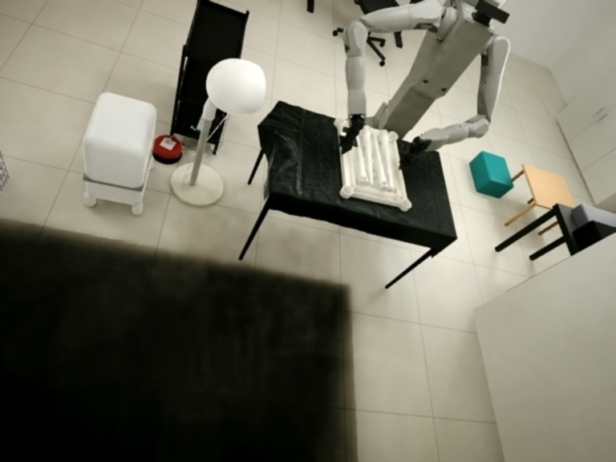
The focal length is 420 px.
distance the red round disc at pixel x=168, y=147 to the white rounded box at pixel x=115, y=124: 0.63 m
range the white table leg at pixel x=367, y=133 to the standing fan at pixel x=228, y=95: 0.82 m
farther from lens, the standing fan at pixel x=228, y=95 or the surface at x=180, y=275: The surface at x=180, y=275
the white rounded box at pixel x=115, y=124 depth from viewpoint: 2.14 m
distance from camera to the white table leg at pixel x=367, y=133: 2.42 m
